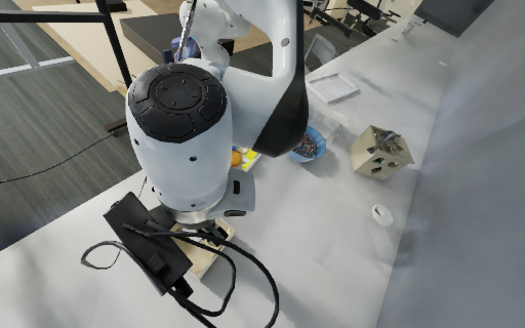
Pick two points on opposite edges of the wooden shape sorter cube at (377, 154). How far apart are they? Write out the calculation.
Physical size ~ 20.8 cm
Edges: (365, 130), (389, 176)
Size in the image = sqrt((389 - 365)**2 + (176 - 130)**2) = 52 px
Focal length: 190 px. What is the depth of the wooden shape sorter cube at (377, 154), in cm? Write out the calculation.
Depth = focal length * physical size / size in the image = 190 * 20.8 / 52 = 76.0 cm
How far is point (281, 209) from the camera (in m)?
0.619
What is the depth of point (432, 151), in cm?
93.7
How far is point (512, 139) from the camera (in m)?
0.557
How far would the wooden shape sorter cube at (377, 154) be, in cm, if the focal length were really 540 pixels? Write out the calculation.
Depth = focal length * physical size / size in the image = 540 * 20.8 / 52 = 216.0 cm
